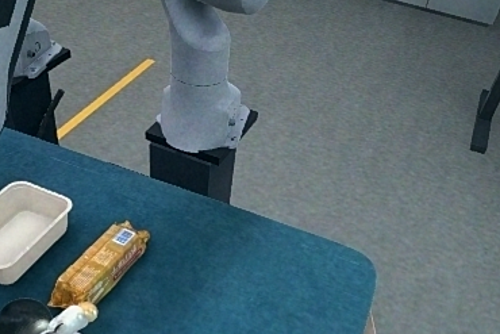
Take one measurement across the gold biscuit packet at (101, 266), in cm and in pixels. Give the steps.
Real size ≈ 17.0 cm
Edges: (60, 308), (137, 231)
Apparent size = sqrt((137 - 60)^2 + (308 - 231)^2) = 109 px
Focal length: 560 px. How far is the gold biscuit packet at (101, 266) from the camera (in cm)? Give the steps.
Depth = focal length * real size / apparent size = 560 * 17.0 / 109 = 87.3 cm
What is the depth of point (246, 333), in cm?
84.2
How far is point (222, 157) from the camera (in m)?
1.129
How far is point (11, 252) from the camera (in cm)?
90.3
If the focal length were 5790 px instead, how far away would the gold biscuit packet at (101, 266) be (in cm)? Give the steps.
Depth = focal length * real size / apparent size = 5790 * 17.0 / 109 = 903.0 cm
